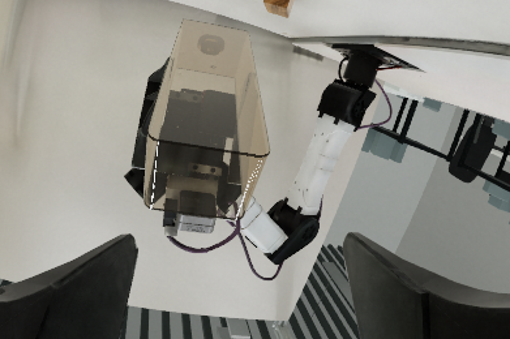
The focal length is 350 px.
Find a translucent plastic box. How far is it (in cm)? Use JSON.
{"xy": [192, 157], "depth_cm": 20.2}
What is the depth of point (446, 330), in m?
0.065
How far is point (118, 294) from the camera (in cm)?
12.3
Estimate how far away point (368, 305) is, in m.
0.112
